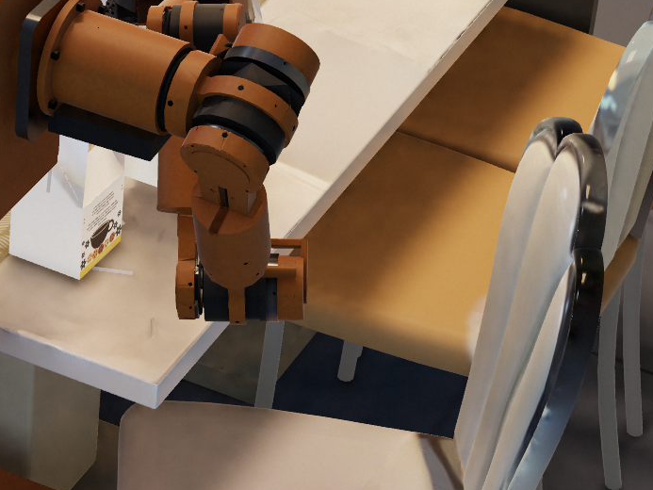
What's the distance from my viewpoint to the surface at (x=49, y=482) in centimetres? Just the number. 448
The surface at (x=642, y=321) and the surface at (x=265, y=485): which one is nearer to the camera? surface at (x=265, y=485)
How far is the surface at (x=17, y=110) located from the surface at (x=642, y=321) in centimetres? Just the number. 196
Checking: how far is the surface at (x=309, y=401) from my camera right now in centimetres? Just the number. 487
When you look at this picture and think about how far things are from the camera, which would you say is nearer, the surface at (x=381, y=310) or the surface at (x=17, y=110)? surface at (x=17, y=110)
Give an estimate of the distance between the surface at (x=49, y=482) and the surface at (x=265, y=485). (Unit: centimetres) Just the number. 58
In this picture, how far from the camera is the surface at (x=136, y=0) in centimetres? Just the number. 381
